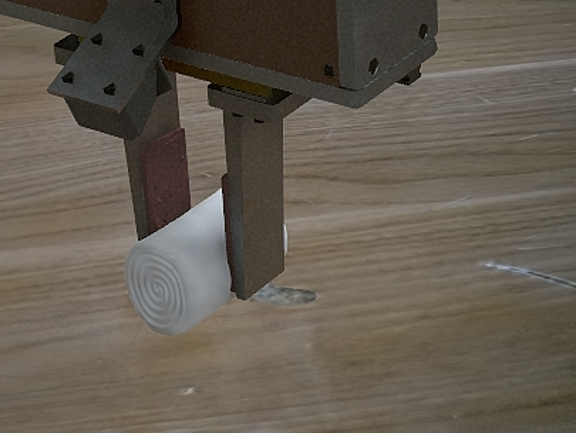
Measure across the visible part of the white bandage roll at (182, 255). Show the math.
True span ≈ 3.2 cm
Opposite edges: (164, 226), (217, 310)
Span in the image = √((217 - 164)² + (310 - 226)²) = 99 px
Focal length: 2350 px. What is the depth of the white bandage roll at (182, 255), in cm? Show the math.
Depth = focal length × true span / span in the image = 2350 × 3.2 / 99 = 76.0 cm
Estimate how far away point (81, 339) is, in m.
0.888
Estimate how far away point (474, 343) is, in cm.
87.0
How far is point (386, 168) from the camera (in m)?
0.980
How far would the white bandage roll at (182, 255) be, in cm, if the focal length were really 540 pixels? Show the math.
Depth = focal length × true span / span in the image = 540 × 3.2 / 99 = 17.5 cm
